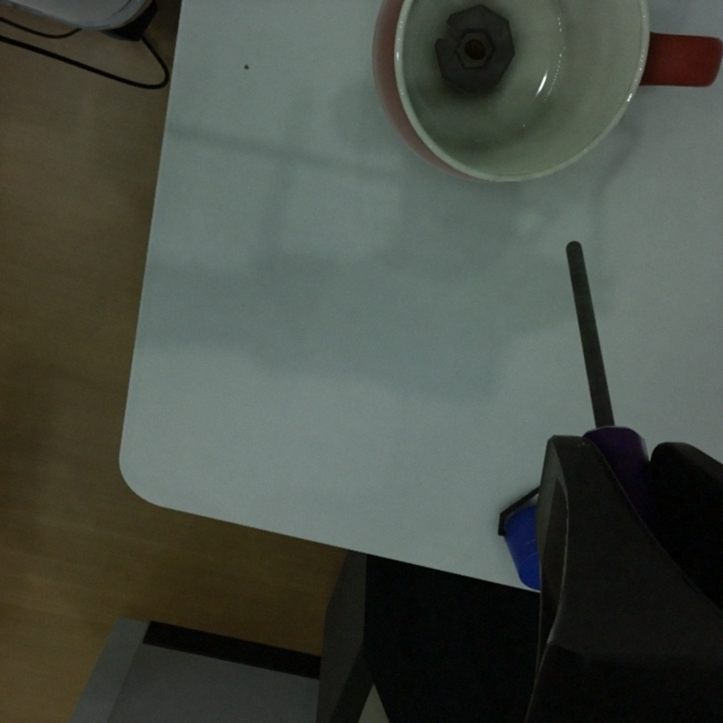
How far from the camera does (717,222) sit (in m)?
0.313

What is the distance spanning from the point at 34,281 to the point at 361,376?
0.960 meters

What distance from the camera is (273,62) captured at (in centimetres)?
28.7

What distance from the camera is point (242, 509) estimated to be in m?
0.389

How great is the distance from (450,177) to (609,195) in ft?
0.252

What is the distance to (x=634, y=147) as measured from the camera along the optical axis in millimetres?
300

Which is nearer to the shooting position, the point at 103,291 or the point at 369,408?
the point at 369,408

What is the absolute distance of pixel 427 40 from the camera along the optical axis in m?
0.278

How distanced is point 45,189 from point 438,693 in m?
0.943

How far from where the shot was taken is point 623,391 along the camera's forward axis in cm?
35.2

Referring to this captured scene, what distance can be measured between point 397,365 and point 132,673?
1.261 metres

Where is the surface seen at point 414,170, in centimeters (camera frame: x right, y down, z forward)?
(2.5, -9.0, 30.6)

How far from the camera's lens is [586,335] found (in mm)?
133

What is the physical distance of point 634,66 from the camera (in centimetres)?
20.8

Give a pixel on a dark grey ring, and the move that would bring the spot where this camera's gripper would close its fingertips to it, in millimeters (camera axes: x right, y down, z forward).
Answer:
(493,72), offset (9, -146, 153)

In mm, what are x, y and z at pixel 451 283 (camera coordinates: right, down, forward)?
(46, -40, 328)

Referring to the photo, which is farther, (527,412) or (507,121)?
(527,412)

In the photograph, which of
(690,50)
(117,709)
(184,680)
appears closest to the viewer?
(690,50)
